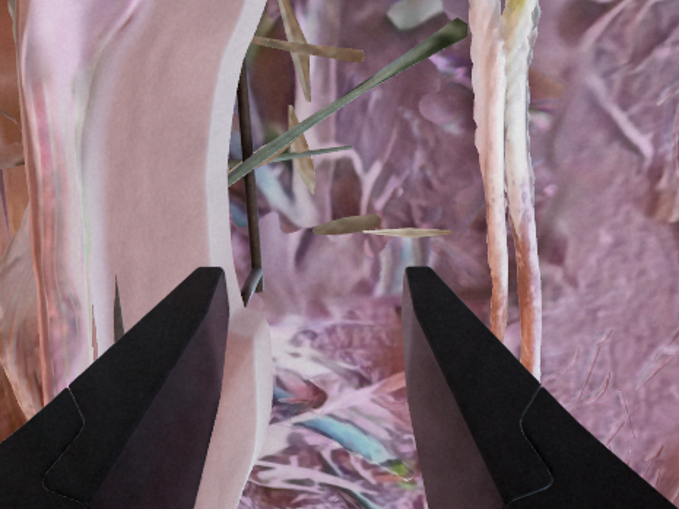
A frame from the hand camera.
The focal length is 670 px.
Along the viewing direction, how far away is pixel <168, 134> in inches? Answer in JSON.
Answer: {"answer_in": 9.5}
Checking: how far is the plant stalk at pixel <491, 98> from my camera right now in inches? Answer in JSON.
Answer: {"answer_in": 15.9}
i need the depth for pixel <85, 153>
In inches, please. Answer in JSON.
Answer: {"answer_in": 6.9}
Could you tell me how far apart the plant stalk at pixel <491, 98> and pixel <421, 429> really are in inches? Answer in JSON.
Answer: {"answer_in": 13.4}
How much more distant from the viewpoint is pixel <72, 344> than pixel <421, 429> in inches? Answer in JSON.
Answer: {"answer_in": 3.7}
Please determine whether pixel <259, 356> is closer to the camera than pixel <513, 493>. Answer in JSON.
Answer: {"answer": false}
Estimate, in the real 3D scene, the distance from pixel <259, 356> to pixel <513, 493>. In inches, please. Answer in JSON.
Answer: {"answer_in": 10.8}
